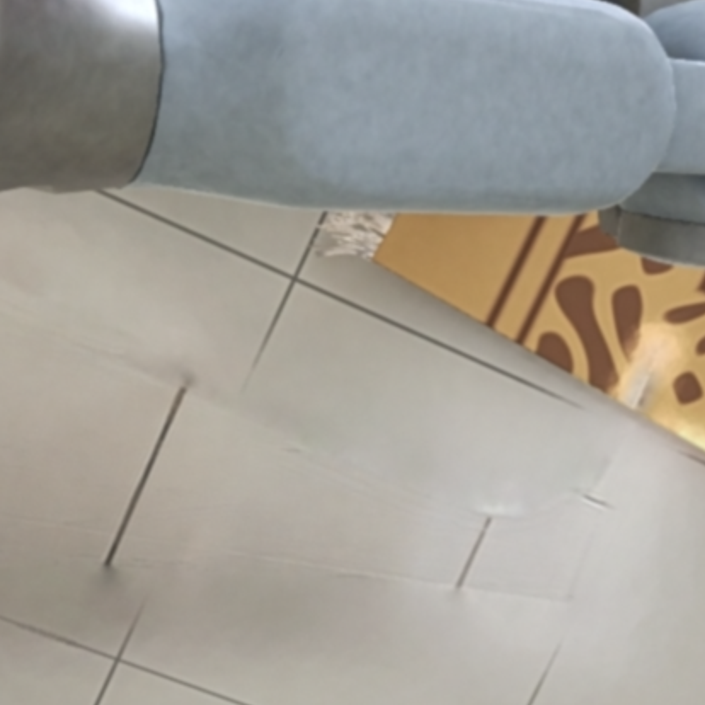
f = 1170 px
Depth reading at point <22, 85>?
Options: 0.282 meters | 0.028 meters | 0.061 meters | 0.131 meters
0.282 meters
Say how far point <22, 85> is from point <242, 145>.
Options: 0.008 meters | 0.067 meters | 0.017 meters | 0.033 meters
0.067 meters
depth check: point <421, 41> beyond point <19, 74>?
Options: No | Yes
Yes
